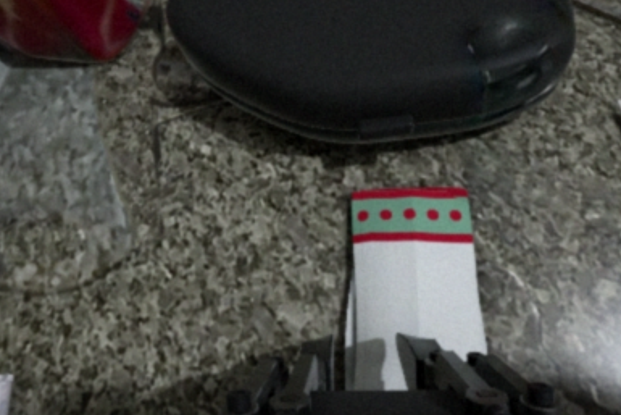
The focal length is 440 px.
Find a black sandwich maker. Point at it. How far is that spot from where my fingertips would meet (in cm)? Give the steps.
Where the fingertips would meet: at (364, 340), depth ≈ 22.5 cm
Black sandwich maker: at (439, 63), depth ≈ 25.2 cm
Forward = object depth − fingertip depth = 25.2 − 22.5 = 2.7 cm
Right of the fingertips ≈ 4.5 cm
Down from the fingertips ≈ -15.0 cm
Distance = √(forward² + right² + down²) = √(2.7² + 4.5² + (-15.0)²) = 15.9 cm
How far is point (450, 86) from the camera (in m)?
0.252
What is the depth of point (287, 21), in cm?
27.8
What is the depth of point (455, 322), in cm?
24.3
